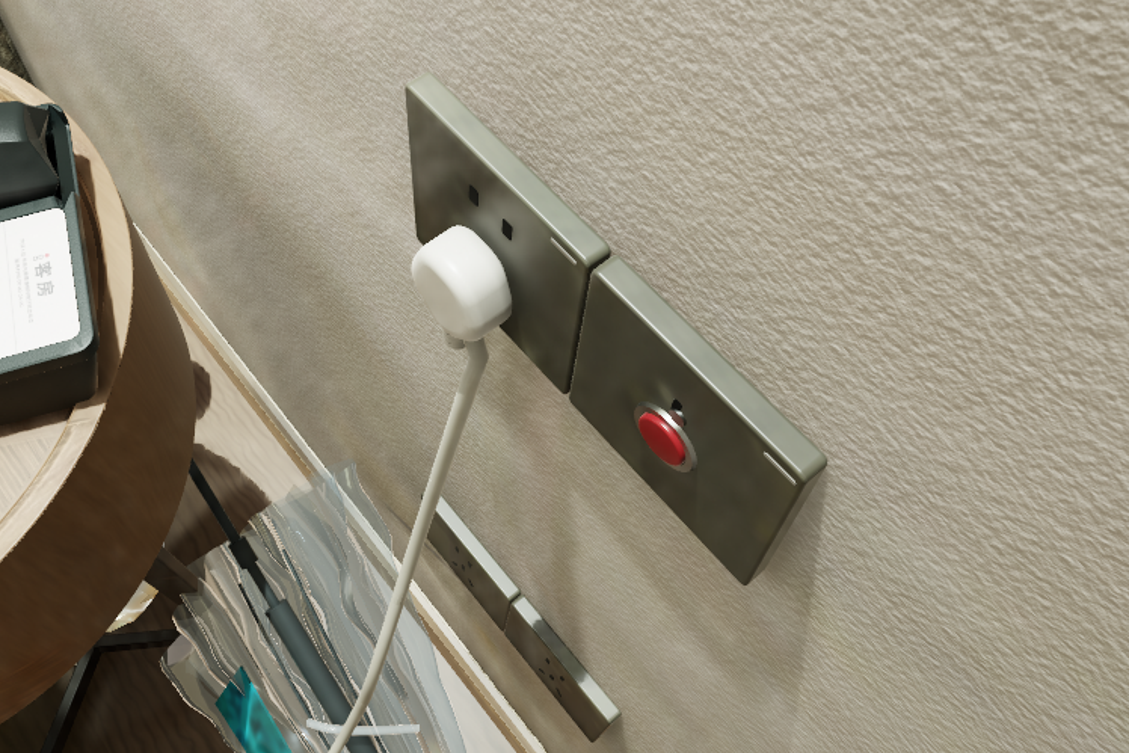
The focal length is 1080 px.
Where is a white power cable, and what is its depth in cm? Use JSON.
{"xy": [415, 540], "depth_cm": 51.4}
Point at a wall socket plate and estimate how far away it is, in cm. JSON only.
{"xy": [559, 316], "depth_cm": 33.4}
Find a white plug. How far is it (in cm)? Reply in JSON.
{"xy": [449, 269], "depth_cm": 34.0}
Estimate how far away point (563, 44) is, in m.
0.26
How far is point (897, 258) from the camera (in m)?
0.21
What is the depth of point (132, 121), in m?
0.81
